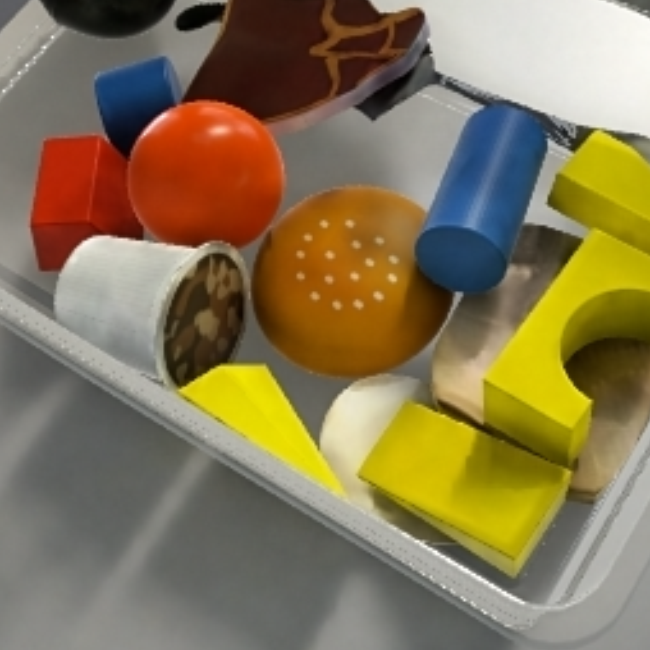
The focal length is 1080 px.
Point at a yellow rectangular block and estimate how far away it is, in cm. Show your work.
Position in the image: (482, 487)
Edge pixels: (434, 526), (492, 437)
Size in pixels = sqrt((492 - 434)**2 + (526 - 437)**2) = 106 px
True size ~ 3.0 cm
Depth = focal length * true size / size in pixels = 1080 * 3.0 / 106 = 30.6 cm
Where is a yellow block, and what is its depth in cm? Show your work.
Position in the image: (600, 300)
Edge pixels: (514, 439), (642, 252)
Size in pixels = sqrt((642 - 514)**2 + (439 - 252)**2) = 227 px
True size ~ 6.4 cm
Depth = focal length * true size / size in pixels = 1080 * 6.4 / 227 = 30.4 cm
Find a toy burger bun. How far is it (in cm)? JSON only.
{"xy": [372, 295], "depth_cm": 33.8}
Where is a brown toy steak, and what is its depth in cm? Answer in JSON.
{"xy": [290, 44], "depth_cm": 38.0}
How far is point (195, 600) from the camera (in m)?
0.329
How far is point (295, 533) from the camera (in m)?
0.333
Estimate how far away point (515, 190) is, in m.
0.331
